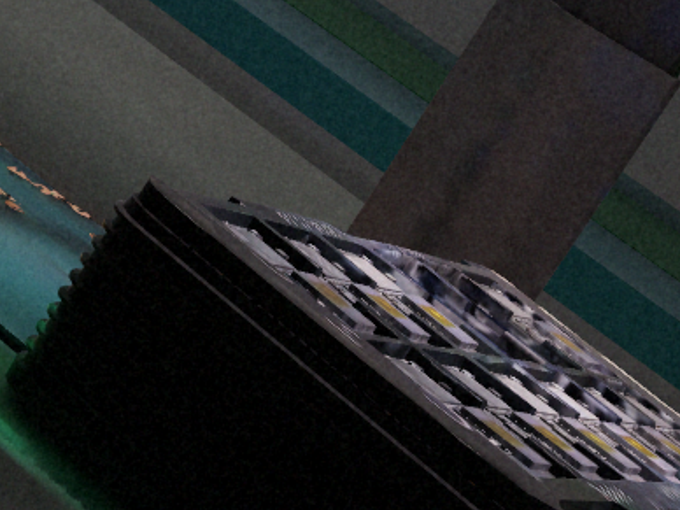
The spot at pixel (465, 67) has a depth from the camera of 220 cm.
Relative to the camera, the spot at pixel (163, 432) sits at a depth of 132 cm.
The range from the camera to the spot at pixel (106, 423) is 133 cm.
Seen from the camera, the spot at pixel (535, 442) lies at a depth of 136 cm.
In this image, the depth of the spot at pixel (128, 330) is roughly 133 cm.
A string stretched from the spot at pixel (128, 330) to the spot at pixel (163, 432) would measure 6 cm.
